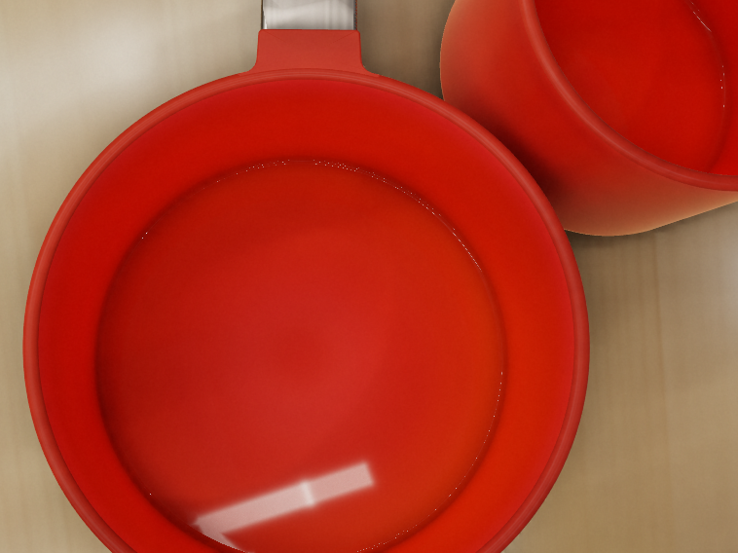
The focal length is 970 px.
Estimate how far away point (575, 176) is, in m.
0.13
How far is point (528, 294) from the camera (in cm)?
14.1
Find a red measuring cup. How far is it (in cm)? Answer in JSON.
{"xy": [364, 362], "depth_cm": 15.6}
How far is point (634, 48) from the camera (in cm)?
15.6
